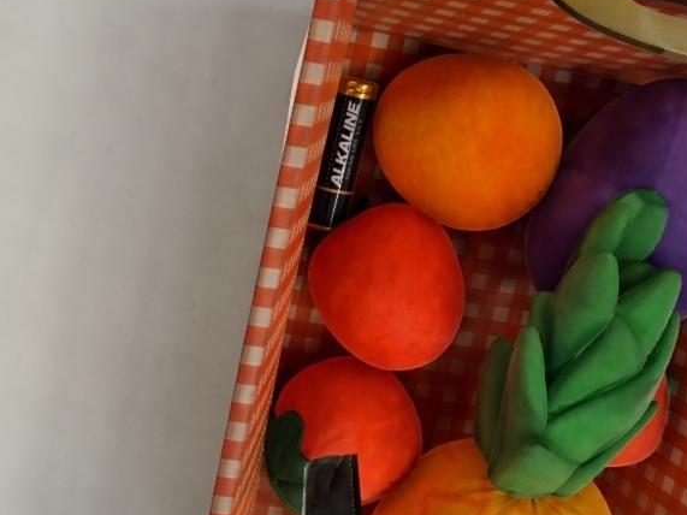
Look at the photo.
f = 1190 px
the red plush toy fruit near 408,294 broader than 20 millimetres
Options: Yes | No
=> Yes
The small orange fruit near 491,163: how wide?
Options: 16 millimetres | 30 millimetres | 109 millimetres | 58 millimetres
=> 58 millimetres
